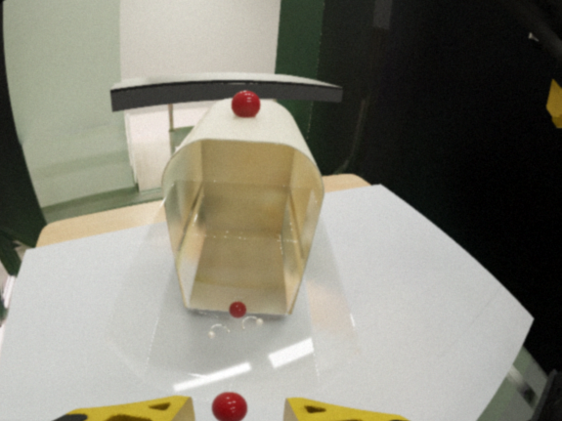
Of the spot at (214, 402) and the cream dome topped box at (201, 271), the fingertips are closer to the spot at (214, 402).
To center on the spot at (227, 100), the arm must translate left.
The gap from the gripper tips to the spot at (192, 162) is around 25.6 cm.
In the pointing direction, the distance still to close between the jaws and the spot at (227, 100) is 23.1 cm.
